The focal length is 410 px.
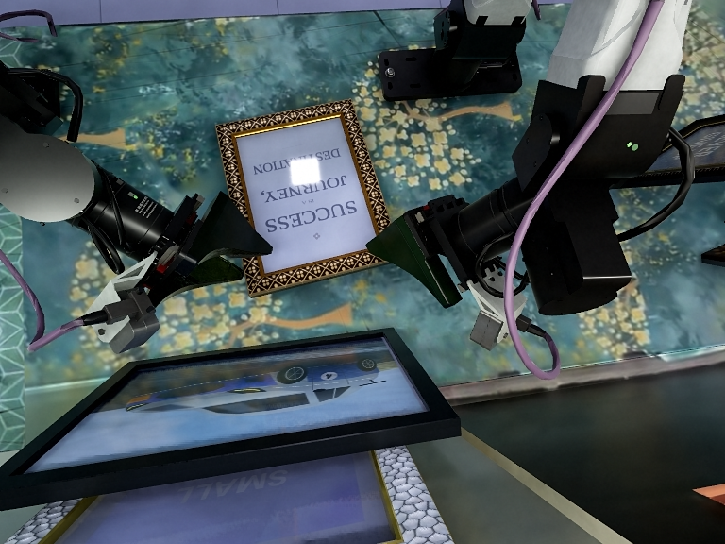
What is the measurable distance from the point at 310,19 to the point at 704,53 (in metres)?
0.61

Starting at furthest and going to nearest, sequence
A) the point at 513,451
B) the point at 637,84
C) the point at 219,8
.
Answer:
the point at 219,8 → the point at 513,451 → the point at 637,84

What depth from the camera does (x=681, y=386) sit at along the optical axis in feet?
1.53

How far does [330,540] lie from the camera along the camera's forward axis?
211 mm

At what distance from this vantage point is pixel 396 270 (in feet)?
1.78

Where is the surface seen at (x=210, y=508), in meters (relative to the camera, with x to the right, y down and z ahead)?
(-0.094, 0.146, 0.255)

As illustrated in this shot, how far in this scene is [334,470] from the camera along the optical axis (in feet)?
0.92

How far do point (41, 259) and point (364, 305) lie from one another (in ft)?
1.32

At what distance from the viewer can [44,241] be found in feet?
1.67

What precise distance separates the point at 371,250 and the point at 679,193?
0.905 feet

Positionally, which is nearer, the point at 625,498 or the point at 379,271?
the point at 625,498

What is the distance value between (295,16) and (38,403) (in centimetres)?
59.8

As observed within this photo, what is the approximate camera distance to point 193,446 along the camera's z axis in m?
0.30

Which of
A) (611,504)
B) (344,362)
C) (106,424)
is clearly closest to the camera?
(611,504)

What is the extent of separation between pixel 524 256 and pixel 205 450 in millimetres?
284

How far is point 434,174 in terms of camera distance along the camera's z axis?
1.867ft

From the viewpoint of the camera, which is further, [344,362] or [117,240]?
[344,362]

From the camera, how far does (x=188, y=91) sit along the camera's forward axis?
1.819 ft

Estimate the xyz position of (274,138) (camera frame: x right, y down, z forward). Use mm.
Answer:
(-116, -175, 541)

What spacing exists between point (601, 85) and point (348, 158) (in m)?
0.33

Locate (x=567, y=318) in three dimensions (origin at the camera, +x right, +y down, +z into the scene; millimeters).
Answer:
(277, 63, 556)

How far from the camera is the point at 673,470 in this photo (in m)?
0.25

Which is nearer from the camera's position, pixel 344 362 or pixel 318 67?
pixel 344 362
